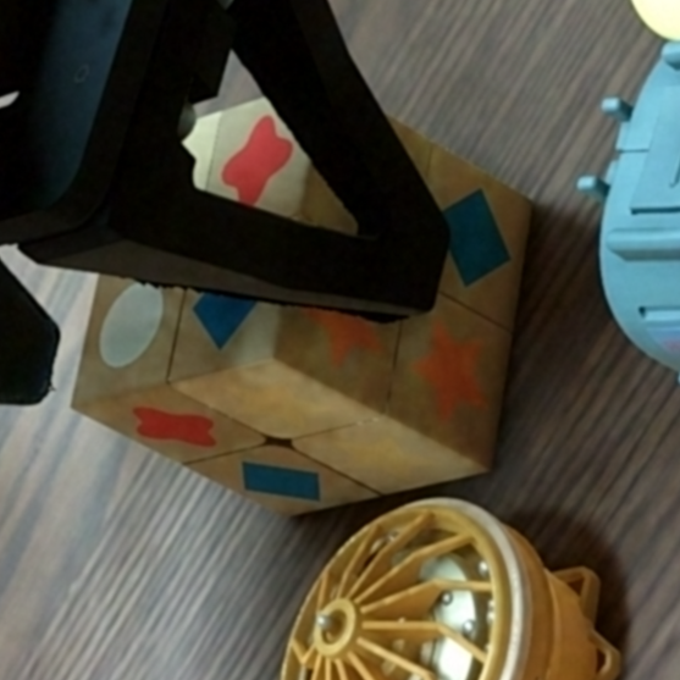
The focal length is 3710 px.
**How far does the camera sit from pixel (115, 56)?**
approximately 49.4cm

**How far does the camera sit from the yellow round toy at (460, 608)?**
approximately 55.3cm

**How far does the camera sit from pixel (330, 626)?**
approximately 55.1cm

